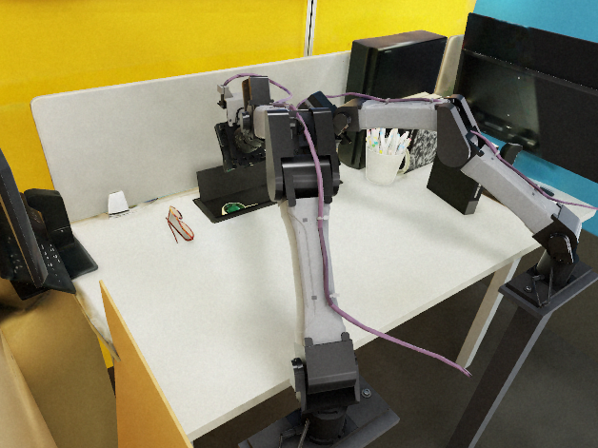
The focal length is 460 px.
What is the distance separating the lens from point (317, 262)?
605 millimetres

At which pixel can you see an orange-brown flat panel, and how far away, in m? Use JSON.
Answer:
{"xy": [162, 439], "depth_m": 0.619}

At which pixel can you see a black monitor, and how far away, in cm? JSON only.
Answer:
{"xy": [35, 261], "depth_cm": 67.5}

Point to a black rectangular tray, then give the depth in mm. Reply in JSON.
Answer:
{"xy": [219, 219], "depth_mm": 1083}

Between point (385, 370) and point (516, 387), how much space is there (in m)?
0.469

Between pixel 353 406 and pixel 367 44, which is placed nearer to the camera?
pixel 353 406

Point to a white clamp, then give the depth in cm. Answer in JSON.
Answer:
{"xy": [114, 209], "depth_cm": 104.5}

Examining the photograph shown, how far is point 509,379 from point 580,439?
2.054 feet

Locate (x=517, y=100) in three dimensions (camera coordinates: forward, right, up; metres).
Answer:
(1.196, 0.558, 0.316)

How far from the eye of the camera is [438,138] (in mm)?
928

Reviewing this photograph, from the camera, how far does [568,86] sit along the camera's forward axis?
1087 millimetres

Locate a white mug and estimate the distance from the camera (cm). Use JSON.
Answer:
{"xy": [386, 166], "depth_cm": 122.9}

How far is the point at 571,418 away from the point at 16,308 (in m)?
1.703

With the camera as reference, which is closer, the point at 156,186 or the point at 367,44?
the point at 156,186

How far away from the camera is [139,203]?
1087 mm

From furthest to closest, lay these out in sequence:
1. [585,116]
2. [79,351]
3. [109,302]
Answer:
1. [585,116]
2. [79,351]
3. [109,302]

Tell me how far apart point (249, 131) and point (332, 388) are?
48.2 centimetres

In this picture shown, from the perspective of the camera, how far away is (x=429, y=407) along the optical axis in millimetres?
1551

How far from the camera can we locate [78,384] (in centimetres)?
104.8

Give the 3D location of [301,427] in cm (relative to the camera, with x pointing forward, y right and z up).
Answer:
(63.5, 0.3, -28.7)

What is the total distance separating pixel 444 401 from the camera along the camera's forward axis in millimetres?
1574

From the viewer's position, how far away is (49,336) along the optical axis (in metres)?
0.932
